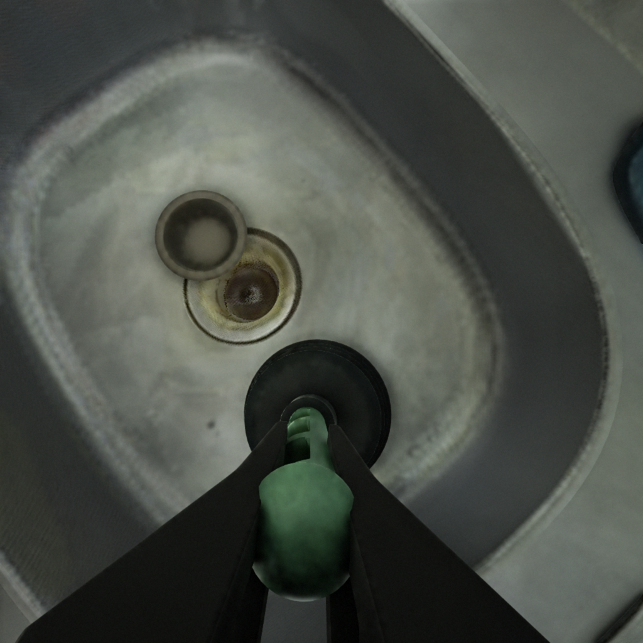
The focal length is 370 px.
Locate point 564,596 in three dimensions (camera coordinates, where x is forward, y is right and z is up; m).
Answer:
(0.149, 0.098, -0.111)

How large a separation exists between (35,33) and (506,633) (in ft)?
1.199

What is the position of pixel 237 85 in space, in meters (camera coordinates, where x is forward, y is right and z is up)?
(0.300, -0.069, 0.193)

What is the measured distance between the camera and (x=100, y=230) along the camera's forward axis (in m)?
0.293

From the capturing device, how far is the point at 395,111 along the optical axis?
24.3 cm

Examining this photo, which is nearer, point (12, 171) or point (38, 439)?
point (38, 439)

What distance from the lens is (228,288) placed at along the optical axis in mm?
319

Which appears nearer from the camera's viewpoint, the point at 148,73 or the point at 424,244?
the point at 424,244

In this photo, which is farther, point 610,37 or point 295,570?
point 610,37

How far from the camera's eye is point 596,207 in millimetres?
171

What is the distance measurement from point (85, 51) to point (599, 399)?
0.386m

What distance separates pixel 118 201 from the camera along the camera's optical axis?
0.296m

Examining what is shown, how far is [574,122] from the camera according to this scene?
177 millimetres

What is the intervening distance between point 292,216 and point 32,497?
239mm

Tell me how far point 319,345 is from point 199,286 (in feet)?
0.396

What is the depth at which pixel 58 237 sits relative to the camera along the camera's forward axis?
0.953ft

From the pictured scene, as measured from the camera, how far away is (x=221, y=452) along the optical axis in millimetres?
264

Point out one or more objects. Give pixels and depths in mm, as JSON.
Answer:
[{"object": "drain strainer", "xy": [219, 226], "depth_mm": 294}]
